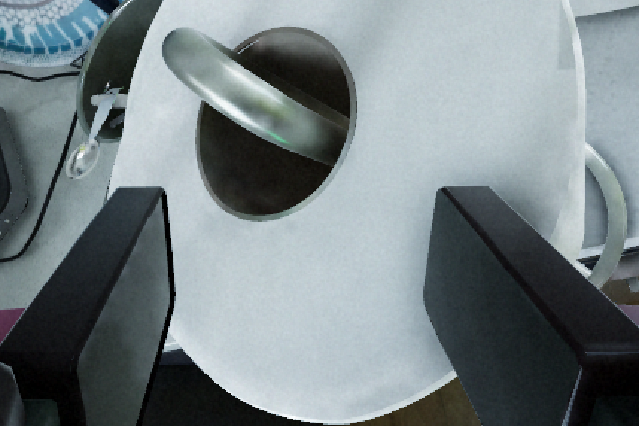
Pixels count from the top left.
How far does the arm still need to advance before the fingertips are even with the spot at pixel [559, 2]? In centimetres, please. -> 1.5 cm.
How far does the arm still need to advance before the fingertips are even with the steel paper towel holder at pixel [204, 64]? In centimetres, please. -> 1.8 cm.
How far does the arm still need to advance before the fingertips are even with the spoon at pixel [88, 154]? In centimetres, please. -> 38.2 cm.
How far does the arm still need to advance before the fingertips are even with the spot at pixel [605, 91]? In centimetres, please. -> 25.9 cm.
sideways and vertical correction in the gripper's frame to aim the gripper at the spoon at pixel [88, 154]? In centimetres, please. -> The gripper should go 18.3 cm left and 11.8 cm down.
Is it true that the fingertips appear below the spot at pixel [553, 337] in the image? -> No.
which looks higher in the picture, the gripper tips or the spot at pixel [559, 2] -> The spot at pixel [559, 2] is higher in the picture.
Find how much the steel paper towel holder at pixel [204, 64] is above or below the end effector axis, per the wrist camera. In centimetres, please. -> 2.5 cm up in the wrist view.
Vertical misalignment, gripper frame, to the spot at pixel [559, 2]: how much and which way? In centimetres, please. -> 3.5 cm up in the tool frame.
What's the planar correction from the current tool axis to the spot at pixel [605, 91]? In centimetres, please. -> To line the gripper up with the spot at pixel [605, 91] in its own frame, it should move 22.1 cm right and 3.1 cm down.
